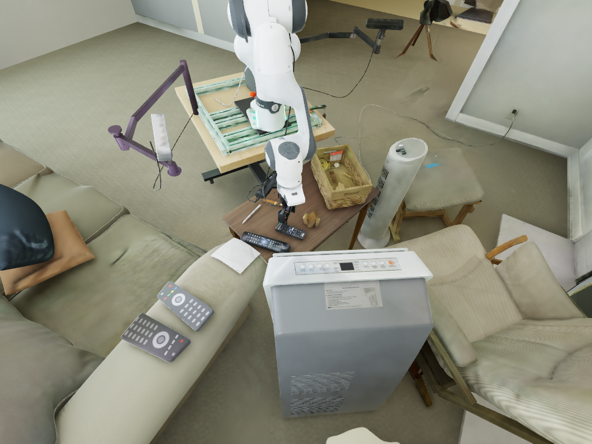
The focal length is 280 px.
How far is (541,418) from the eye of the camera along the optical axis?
636mm

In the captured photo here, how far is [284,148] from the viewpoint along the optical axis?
0.87m

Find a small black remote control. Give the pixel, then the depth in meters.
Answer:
(296,233), 1.191 meters

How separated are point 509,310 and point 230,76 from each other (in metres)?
1.89

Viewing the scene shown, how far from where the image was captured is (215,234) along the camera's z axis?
1901 mm

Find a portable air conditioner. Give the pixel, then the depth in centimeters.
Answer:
(354, 310), 77.8 centimeters

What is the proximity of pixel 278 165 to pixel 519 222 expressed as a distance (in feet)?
6.67

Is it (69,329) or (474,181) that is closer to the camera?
(69,329)

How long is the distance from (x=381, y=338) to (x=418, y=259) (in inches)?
10.24

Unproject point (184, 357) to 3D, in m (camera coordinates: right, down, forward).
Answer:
(-0.321, 0.389, 0.805)

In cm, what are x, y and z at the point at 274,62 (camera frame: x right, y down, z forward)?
(-5.8, -42.5, 74.7)

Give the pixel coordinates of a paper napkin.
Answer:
(243, 256)

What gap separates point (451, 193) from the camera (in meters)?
1.62

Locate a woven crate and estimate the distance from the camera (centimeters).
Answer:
(345,199), 125.5 centimeters

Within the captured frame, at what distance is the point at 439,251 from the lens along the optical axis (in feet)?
4.26

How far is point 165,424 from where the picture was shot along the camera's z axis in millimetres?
1224

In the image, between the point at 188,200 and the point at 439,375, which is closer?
the point at 439,375

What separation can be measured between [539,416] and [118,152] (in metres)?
2.89

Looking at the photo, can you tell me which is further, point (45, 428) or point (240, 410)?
point (240, 410)

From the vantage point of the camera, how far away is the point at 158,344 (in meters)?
0.78

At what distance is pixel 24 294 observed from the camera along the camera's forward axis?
1.14 m
